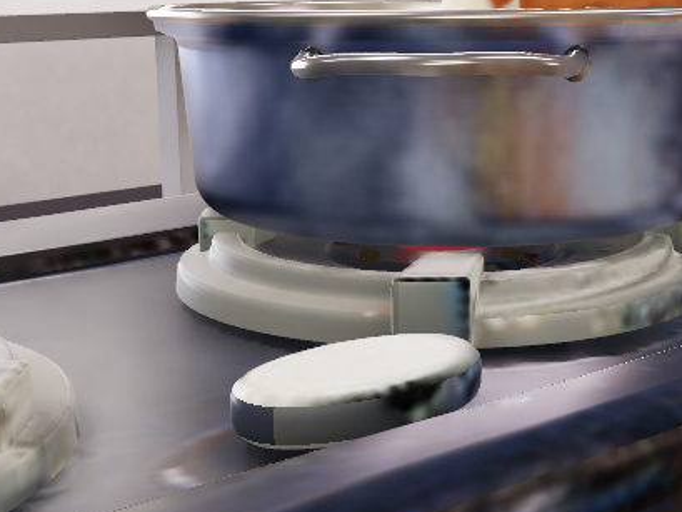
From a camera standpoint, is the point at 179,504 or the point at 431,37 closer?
the point at 179,504

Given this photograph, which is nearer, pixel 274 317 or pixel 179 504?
pixel 179 504

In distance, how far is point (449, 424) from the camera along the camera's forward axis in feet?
0.445

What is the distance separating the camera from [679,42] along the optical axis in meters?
0.178

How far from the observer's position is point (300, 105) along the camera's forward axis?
0.180 meters

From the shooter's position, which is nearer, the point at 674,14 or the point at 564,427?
the point at 564,427

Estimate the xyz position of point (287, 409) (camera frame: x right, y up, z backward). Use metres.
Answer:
(-0.005, -0.016, -0.133)

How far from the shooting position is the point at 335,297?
178 millimetres

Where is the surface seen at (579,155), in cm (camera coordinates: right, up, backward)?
(3.2, 1.4, -17.6)

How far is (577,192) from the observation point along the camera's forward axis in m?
0.177

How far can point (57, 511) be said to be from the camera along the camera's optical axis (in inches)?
4.91

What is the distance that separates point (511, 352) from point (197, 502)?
0.072m

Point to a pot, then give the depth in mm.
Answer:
(424, 134), 174 mm

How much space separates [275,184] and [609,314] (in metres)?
0.050

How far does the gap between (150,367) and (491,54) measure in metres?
0.060

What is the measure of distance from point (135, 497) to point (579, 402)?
0.049 metres

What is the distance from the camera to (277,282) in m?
0.184

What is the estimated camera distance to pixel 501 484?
4.91 inches
